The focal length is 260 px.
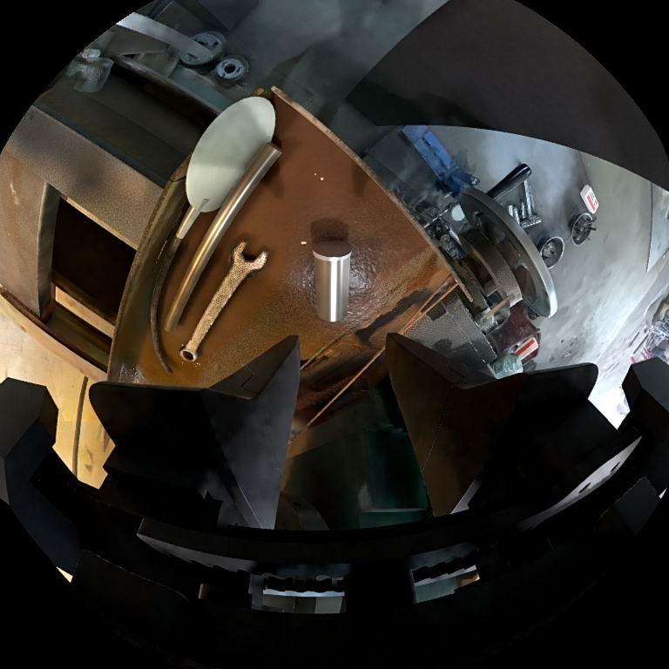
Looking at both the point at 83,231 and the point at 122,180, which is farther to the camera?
the point at 83,231

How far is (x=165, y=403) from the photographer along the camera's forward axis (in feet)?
0.110

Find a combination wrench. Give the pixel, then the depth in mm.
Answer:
(230,283), 154 mm

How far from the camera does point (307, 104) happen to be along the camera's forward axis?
584mm

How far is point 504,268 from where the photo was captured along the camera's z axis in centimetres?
20.3

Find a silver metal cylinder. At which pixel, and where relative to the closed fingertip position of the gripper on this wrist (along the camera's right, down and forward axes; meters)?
(334, 258), offset (-0.004, -0.044, 0.021)

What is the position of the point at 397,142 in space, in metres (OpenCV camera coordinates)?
(0.207, -0.630, 0.682)

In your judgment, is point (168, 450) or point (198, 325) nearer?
point (168, 450)

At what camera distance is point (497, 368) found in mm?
664

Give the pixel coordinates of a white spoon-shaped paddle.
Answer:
(251, 132)

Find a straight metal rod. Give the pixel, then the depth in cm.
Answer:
[253, 176], 10.7 cm

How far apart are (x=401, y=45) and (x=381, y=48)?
2.116 feet

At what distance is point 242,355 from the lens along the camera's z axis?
21.0 centimetres

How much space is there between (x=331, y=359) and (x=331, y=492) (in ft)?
0.467

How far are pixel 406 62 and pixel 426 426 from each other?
0.368 m

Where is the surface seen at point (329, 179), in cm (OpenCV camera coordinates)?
(-0.2, -8.0, 12.0)

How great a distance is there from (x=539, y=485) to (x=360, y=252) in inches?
5.66

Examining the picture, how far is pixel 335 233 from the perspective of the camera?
14.2 centimetres

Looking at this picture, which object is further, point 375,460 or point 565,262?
point 565,262

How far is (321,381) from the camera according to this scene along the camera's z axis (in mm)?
255

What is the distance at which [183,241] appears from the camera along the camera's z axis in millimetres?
137
